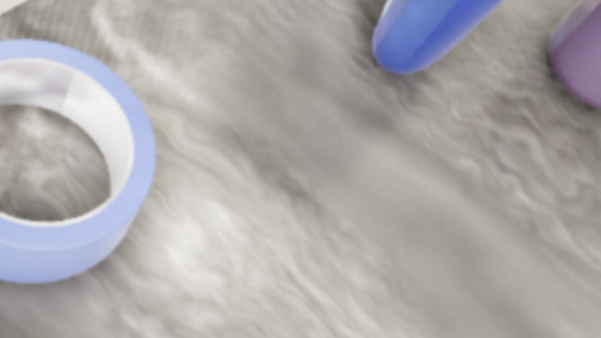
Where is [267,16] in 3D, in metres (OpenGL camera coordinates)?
(-0.018, 0.084, -0.590)

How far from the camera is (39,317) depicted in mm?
457

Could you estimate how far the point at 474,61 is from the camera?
634mm

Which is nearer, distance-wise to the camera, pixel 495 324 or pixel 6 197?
pixel 6 197

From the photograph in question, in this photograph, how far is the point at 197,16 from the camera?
0.571m

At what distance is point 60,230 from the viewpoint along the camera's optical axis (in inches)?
17.33

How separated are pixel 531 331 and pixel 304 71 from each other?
0.180 metres

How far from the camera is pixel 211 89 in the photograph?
0.552m

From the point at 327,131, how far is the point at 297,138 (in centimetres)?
1.9

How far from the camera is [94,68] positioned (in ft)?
1.593

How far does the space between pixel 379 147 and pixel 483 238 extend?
0.239ft

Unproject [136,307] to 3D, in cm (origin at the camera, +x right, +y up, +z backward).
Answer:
(-7.4, -6.2, -47.7)

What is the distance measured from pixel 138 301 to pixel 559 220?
249 mm

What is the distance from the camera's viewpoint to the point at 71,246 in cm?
43.9

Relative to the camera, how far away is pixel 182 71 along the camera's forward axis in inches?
21.66

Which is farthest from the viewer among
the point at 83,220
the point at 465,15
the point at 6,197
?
the point at 465,15

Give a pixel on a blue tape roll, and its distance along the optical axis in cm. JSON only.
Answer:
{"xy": [62, 255], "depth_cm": 44.3}
